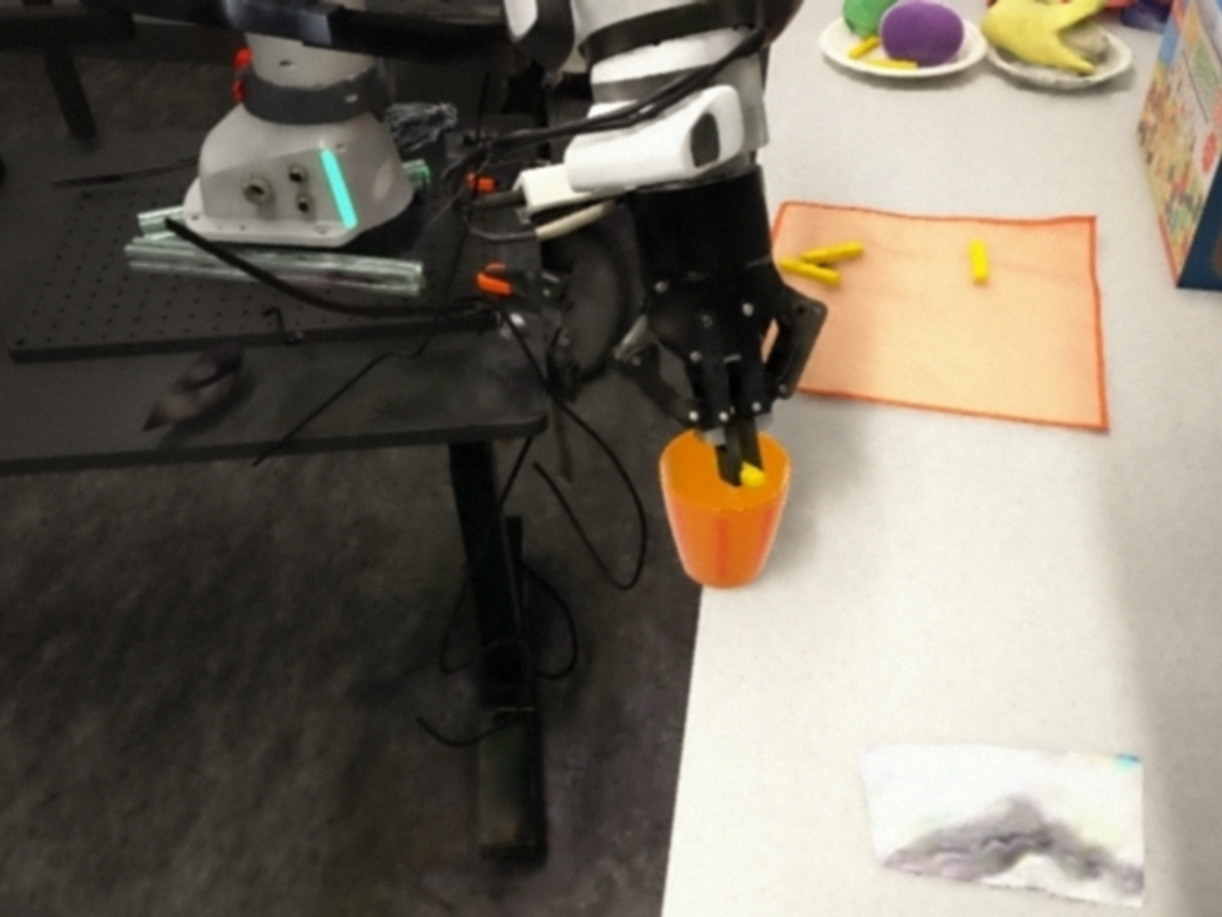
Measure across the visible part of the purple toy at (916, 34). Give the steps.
True size ≈ 8.7 cm
Edges: (879, 34), (964, 34)
Apparent size = 964 − 879 = 85 px
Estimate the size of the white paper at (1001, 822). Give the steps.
True size ≈ 14.4 cm
Edges: (868, 815), (1143, 831)
Apparent size = √((1143 − 868)² + (831 − 815)²) = 275 px
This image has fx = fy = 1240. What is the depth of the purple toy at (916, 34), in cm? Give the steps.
Distance = focal length × true size ÷ apparent size = 1240 × 8.7 ÷ 85 = 126.9 cm
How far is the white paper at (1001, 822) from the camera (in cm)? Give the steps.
Distance = focal length × true size ÷ apparent size = 1240 × 14.4 ÷ 275 = 64.9 cm
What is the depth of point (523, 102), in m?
2.154
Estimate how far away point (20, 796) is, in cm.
169.6
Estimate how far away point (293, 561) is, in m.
2.020
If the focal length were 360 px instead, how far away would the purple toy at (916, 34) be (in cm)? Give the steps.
Distance = focal length × true size ÷ apparent size = 360 × 8.7 ÷ 85 = 36.8 cm
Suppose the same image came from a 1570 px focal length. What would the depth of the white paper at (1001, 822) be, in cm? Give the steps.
Distance = focal length × true size ÷ apparent size = 1570 × 14.4 ÷ 275 = 82.2 cm
